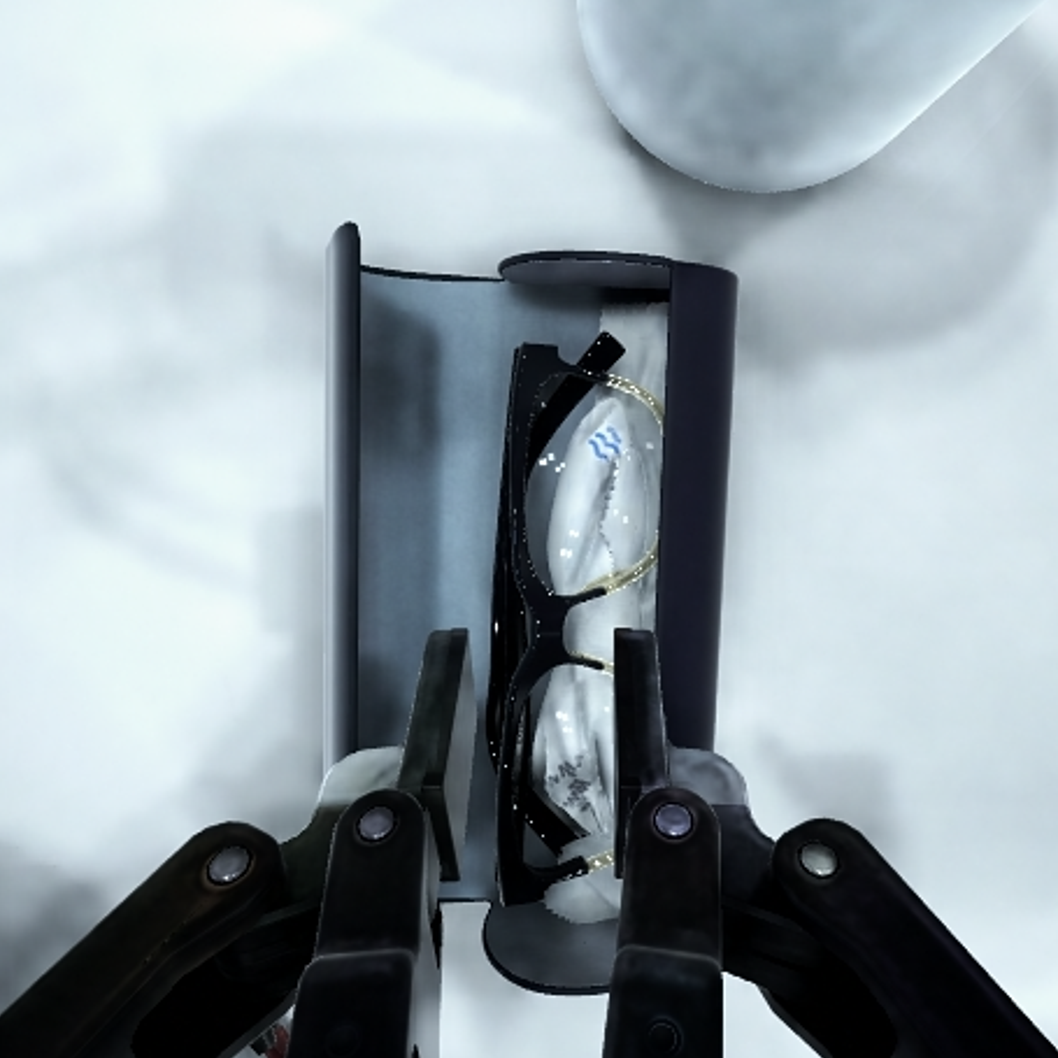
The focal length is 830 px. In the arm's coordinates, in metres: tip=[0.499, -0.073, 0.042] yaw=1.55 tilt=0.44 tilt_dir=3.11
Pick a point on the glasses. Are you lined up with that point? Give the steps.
Glasses: at (554, 484)
Where the gripper would land: (551, 623)
Error right in the picture: about 0.000 m
Error up in the picture: about 0.031 m
Picture right, in the arm's axes = (cos(yaw), sin(yaw)) = (cos(1.55), sin(1.55)) = (0.021, 1.000)
Picture up, in the arm's axes = (-sin(yaw), cos(yaw)) = (-1.000, 0.021)
Move = error right * picture right + error up * picture up = 0.000 * (0.021, 1.000) + 0.031 * (-1.000, 0.021) = (-0.031, 0.001) m
Target = tip + move = (0.499, -0.073) + (-0.031, 0.001) = (0.468, -0.072) m
Distance to move = sqrt((-0.031)^2 + 0.001^2) = 0.031 m
Lined up (within 0.02 m)? 0.031 >= 0.02, so no
